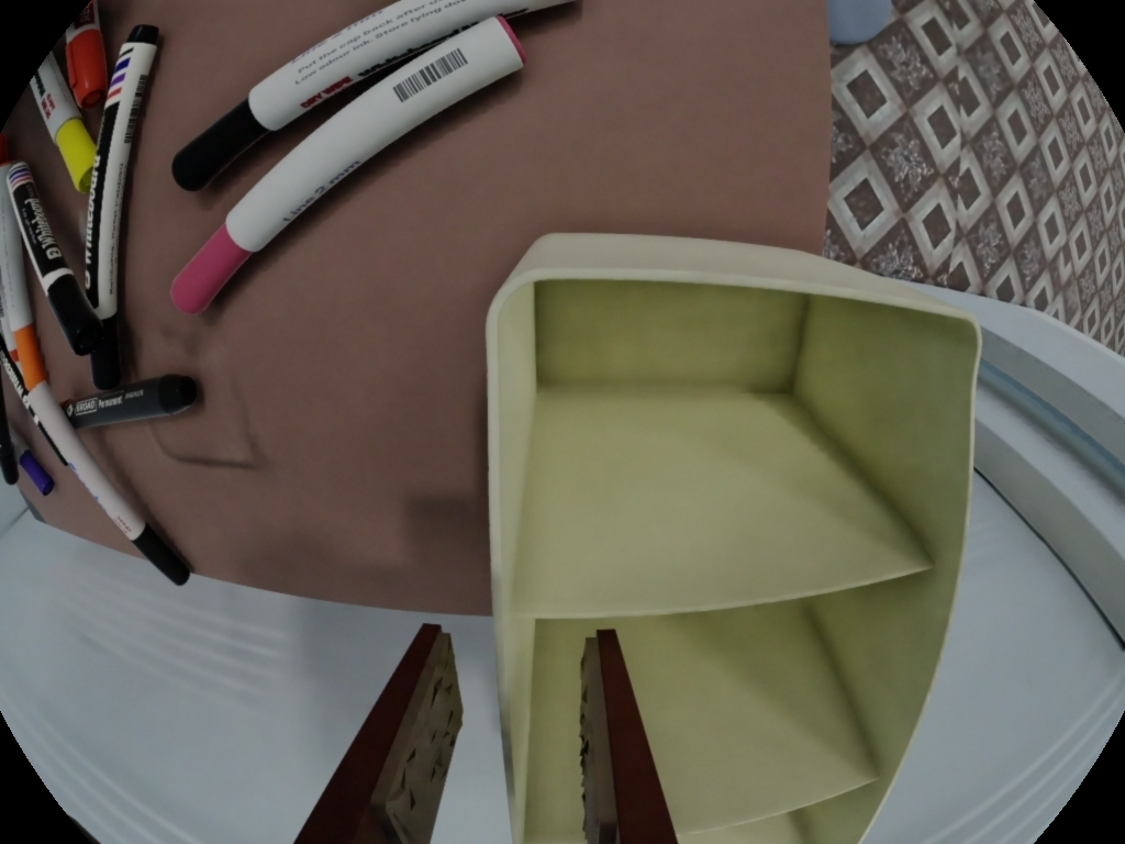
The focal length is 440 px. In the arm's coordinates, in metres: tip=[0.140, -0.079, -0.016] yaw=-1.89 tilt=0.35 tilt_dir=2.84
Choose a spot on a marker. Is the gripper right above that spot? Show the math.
Marker: pixel (429, 74)
Spot straight below the gripper: (535, 452)
Offset right in the image ≈ -0.022 m
Offset up in the image ≈ 0.113 m
Image right, in the arm's axes = (cos(yaw), sin(yaw)) = (cos(-1.89), sin(-1.89)) = (-0.314, -0.949)
Image up, in the arm's axes = (-sin(yaw), cos(yaw)) = (0.949, -0.314)
Move = offset right × image right + offset up × image up = -0.022 × (-0.314, -0.949) + 0.113 × (0.949, -0.314) = (0.114, -0.015) m
Target = tip + move = (0.140, -0.079) + (0.114, -0.015) = (0.254, -0.094) m
Distance to move = √(0.114² + (-0.015)²) = 0.115 m
Lined up (within 0.02 m)? 0.115 ≥ 0.02, so no
